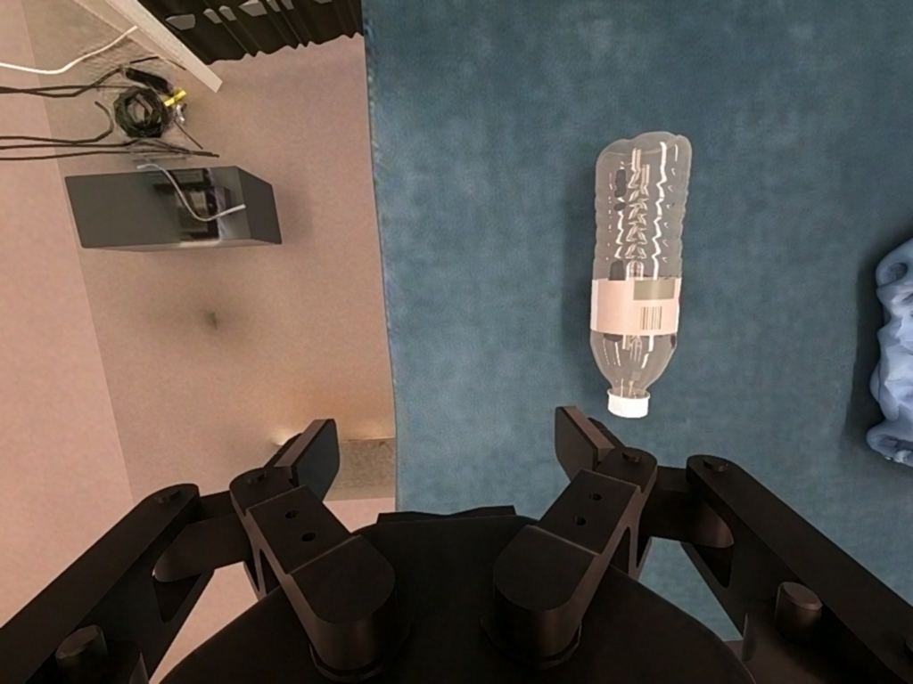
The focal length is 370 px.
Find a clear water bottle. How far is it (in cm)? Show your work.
Position in the image: (642, 265)
Endpoints: (624, 397), (646, 132)
Size in pixels = sqrt((646 - 624)**2 + (397 - 132)**2) = 266 px
Real size ~ 19.6 cm
Depth = focal length * real size / size in pixels = 370 * 19.6 / 266 = 27.3 cm
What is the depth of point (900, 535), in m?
0.389
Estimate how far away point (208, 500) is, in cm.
9.7
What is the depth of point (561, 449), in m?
0.138
